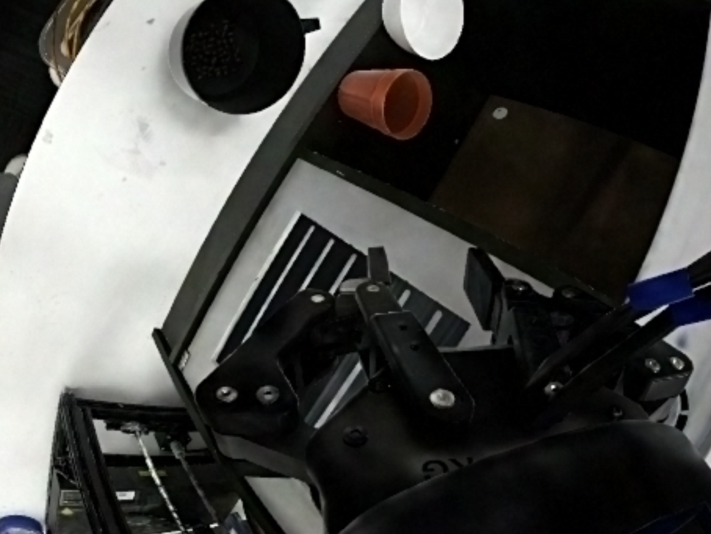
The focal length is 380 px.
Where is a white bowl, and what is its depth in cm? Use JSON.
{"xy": [439, 13], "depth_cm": 41.0}
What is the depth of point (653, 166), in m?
0.405
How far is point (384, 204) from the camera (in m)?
0.311
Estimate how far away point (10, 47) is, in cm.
63.1
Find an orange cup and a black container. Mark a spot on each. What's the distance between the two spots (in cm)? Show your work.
Orange cup: pixel (393, 102), depth ≈ 41.3 cm
Black container: pixel (262, 69), depth ≈ 38.5 cm
Gap across the image ≈ 15.4 cm
Depth gap = 41.3 - 38.5 = 2.8 cm
Distance = √(gap across the image² + depth gap²) = √(15.4² + 2.8²) = 15.7 cm
